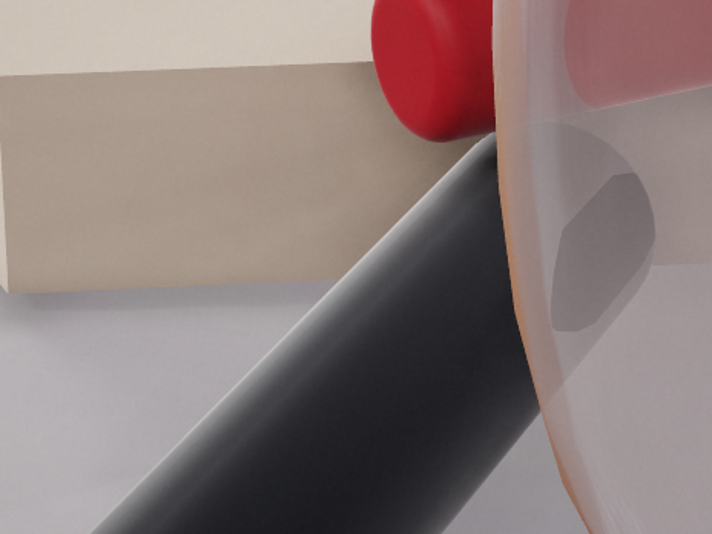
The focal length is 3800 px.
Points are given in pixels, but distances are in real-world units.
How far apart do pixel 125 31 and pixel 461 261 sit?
0.089 meters

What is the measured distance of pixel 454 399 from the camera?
44.9 cm

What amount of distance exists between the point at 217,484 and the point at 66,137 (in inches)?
4.80

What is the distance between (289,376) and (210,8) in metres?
0.122

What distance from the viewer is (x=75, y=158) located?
0.526m

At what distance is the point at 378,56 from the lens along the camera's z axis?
498 mm

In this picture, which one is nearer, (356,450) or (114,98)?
(356,450)

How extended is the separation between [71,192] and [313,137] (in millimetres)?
34

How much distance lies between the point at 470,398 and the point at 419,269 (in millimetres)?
22

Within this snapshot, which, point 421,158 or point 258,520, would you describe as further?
point 421,158

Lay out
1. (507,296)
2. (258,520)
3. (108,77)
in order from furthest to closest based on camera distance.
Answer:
(108,77), (507,296), (258,520)

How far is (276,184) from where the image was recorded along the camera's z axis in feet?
1.738

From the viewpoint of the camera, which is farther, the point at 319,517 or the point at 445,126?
the point at 445,126

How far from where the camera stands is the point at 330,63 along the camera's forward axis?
0.524 metres

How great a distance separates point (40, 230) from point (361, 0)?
6.0cm

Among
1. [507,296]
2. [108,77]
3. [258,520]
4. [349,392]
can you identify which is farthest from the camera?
[108,77]

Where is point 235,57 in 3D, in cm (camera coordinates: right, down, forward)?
(-1.7, -2.9, 52.7)

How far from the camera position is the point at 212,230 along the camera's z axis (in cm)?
53.1

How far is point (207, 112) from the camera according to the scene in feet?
1.723

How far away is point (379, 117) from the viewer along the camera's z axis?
527 mm

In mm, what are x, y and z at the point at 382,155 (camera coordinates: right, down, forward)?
(4, -15, 529)

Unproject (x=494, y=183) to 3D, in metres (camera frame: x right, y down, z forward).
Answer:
(0.018, -0.011, 0.492)

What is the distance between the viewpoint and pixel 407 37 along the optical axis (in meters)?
0.490
